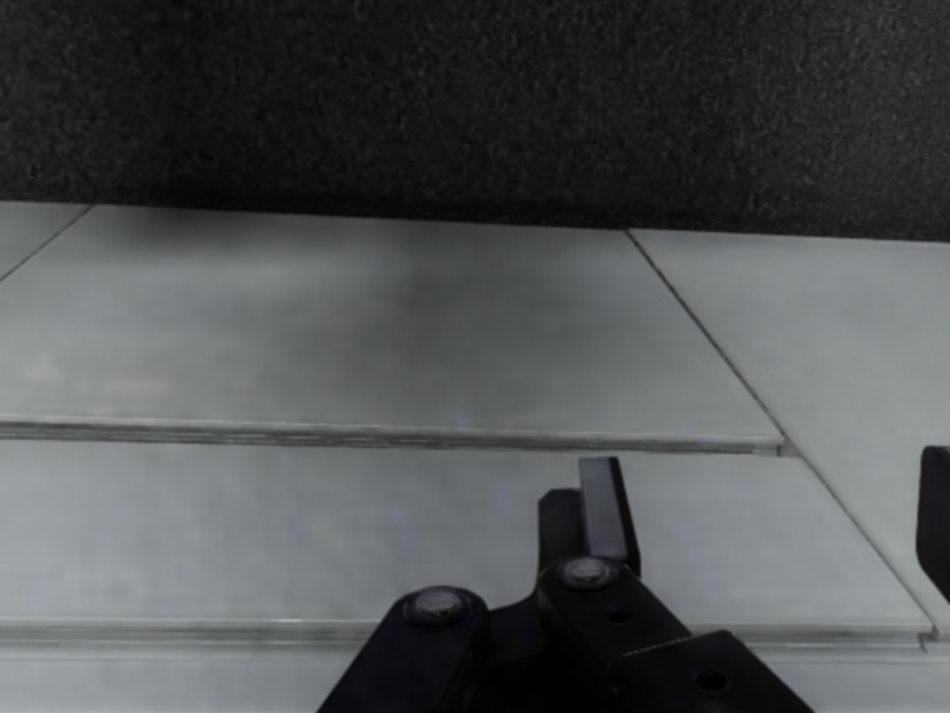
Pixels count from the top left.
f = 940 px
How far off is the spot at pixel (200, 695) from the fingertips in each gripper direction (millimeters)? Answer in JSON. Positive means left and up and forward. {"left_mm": 167, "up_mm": -163, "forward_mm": 167}
